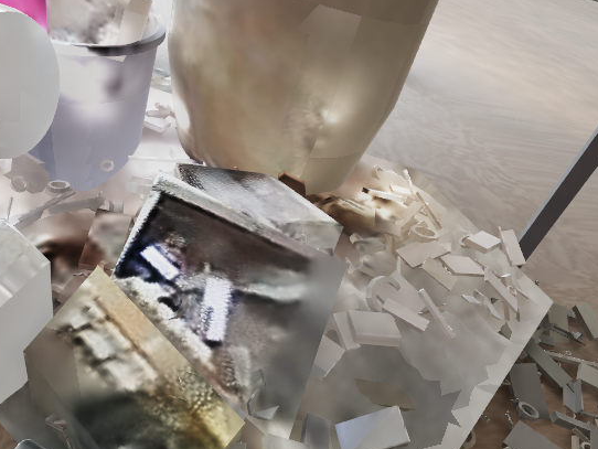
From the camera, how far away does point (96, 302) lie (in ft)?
1.464

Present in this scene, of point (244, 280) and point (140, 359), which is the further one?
point (244, 280)

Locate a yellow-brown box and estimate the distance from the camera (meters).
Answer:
[136,395], 0.392 meters

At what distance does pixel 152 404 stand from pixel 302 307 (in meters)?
0.179

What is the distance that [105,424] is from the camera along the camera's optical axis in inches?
14.58

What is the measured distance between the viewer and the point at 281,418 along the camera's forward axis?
1.407ft

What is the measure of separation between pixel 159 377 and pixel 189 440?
0.060 m

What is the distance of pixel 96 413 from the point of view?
0.375 meters

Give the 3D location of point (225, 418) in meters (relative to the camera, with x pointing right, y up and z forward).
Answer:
(-0.061, -0.161, 0.395)

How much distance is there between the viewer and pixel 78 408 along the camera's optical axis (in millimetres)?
374

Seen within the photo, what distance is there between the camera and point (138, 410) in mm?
384

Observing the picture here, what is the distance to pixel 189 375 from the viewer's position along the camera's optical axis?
41.5 centimetres

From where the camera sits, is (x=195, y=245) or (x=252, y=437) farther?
(x=195, y=245)

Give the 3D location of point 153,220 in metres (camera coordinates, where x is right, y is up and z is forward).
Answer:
(-0.165, 0.005, 0.545)

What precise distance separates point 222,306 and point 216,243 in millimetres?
77

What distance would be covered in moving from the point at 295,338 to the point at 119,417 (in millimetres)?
178

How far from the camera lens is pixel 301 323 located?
1.613 feet

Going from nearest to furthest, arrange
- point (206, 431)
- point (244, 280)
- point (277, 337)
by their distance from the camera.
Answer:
point (206, 431) < point (277, 337) < point (244, 280)
